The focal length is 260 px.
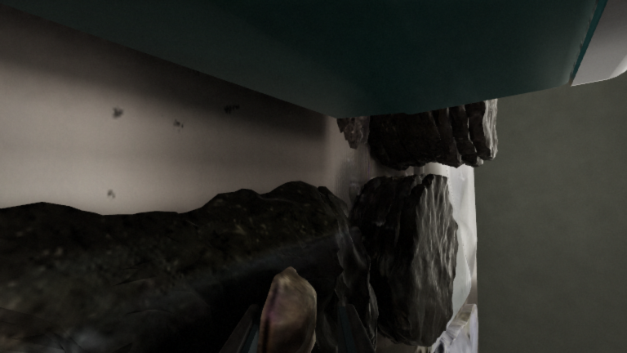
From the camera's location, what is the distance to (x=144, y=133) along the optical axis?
0.444 feet

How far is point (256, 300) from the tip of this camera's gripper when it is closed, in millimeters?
35

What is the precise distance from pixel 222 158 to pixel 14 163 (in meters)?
0.089

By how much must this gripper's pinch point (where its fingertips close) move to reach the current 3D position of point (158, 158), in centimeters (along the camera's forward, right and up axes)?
(3.1, -7.9, 7.5)

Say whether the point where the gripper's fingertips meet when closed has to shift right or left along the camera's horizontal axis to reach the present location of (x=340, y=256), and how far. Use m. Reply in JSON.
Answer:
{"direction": "right", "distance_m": 0.025}

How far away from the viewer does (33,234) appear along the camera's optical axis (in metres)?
0.098

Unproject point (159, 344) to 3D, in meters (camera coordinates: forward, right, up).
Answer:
(0.103, -0.061, -0.067)

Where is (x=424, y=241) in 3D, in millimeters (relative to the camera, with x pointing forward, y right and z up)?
(257, 111, -65)

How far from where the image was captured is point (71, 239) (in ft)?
0.340

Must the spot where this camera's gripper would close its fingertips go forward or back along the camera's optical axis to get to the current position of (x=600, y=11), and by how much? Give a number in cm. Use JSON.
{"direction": "back", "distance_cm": 2.8}

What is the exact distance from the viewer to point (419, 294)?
0.243 meters

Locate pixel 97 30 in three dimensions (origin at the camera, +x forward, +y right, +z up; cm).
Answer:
(9.6, -8.0, 5.4)

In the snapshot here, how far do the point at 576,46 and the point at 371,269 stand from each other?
0.682ft

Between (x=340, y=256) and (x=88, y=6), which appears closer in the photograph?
(x=88, y=6)

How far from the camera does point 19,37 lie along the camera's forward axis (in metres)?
0.103

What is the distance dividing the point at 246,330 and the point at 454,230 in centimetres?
34.2

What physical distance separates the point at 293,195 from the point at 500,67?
14.8 cm

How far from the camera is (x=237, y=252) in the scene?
0.473 ft

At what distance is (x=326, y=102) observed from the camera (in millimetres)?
174

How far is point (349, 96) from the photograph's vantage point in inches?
6.17

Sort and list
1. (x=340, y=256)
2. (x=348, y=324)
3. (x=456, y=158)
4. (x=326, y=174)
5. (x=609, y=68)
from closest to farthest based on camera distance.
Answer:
(x=348, y=324) → (x=609, y=68) → (x=340, y=256) → (x=326, y=174) → (x=456, y=158)

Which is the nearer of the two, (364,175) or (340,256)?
(340,256)

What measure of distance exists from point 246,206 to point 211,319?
0.074m

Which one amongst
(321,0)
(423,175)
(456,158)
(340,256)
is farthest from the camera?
(423,175)

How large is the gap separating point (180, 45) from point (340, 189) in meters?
0.198

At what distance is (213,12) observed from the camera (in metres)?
0.079

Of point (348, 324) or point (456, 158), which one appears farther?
point (456, 158)
